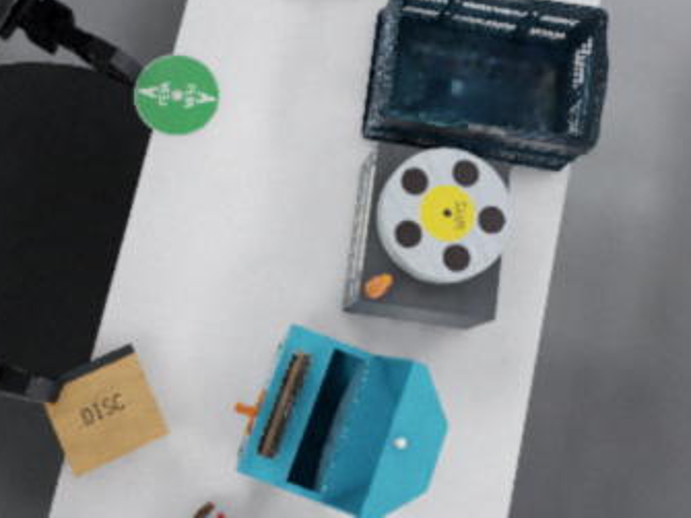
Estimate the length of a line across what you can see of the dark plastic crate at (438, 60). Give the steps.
Actual size ≈ 34.7 cm
Edge pixels: (371, 55), (605, 95)
Apparent size = √((605 − 371)² + (95 − 55)²) = 237 px
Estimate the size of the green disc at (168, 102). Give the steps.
Actual size ≈ 11.7 cm
Edge pixels: (148, 123), (206, 66)
Apparent size = √((206 − 148)² + (123 − 66)²) = 81 px
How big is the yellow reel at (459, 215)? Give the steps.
Actual size ≈ 17.4 cm
Edge pixels: (377, 215), (511, 215)
Apparent size = 511 − 377 = 134 px
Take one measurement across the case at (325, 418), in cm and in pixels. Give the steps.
Actual size ≈ 24.7 cm
Edge pixels: (258, 396), (439, 456)
Apparent size = √((439 − 258)² + (456 − 396)²) = 191 px
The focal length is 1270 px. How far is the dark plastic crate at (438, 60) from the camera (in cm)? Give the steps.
Distance from the camera = focal length × actual size / apparent size = 1270 × 34.7 / 237 = 185.9 cm
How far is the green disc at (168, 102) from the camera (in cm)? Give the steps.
Distance from the camera = focal length × actual size / apparent size = 1270 × 11.7 / 81 = 183.4 cm
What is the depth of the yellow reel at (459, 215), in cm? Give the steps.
Distance from the camera = focal length × actual size / apparent size = 1270 × 17.4 / 134 = 164.9 cm
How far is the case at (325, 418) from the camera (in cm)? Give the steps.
Distance from the camera = focal length × actual size / apparent size = 1270 × 24.7 / 191 = 164.2 cm
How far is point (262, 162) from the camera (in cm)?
180.6
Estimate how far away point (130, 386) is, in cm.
165.8
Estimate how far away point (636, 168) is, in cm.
269.2
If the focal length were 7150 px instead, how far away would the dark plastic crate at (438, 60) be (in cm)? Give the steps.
Distance from the camera = focal length × actual size / apparent size = 7150 × 34.7 / 237 = 1046.9 cm
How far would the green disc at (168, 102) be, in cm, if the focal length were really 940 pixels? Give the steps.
Distance from the camera = focal length × actual size / apparent size = 940 × 11.7 / 81 = 135.8 cm
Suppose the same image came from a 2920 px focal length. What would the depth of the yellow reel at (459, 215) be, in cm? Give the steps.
Distance from the camera = focal length × actual size / apparent size = 2920 × 17.4 / 134 = 379.2 cm
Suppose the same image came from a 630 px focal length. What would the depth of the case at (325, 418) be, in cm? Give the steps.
Distance from the camera = focal length × actual size / apparent size = 630 × 24.7 / 191 = 81.5 cm
